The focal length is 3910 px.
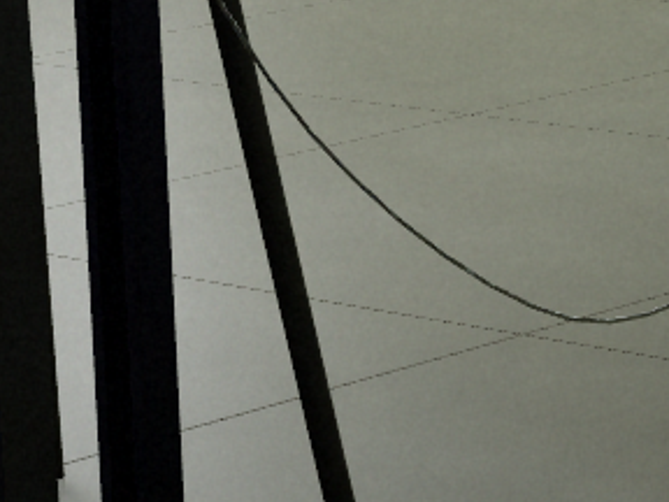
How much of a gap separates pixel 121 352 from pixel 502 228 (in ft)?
5.87

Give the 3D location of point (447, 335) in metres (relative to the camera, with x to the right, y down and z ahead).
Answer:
(0.097, 0.073, 3.383)

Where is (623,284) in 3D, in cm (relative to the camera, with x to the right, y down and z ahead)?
(26.3, 3.1, 355.4)

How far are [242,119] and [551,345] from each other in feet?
2.35

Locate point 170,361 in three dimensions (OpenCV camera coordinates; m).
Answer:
(-0.085, 0.057, 2.036)

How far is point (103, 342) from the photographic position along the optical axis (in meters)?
2.04

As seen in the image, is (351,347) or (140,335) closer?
(140,335)

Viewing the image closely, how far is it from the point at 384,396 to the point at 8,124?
922 millimetres

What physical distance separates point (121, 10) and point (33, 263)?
0.38m

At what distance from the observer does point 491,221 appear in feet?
12.68

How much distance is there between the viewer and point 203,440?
306.3cm

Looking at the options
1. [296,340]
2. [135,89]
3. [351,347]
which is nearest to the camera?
[135,89]

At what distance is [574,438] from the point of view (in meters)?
3.02

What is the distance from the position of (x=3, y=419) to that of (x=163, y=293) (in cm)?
33.3

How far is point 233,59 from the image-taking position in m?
2.67

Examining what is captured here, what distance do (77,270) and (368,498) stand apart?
90.7 cm

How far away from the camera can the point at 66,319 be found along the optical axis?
138.38 inches

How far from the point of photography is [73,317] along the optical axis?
11.559 ft

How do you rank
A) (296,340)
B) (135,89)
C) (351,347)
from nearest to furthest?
(135,89) < (296,340) < (351,347)

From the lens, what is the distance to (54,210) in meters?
4.03

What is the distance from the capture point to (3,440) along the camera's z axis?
2.33 m

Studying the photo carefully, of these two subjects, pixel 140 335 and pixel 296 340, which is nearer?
pixel 140 335
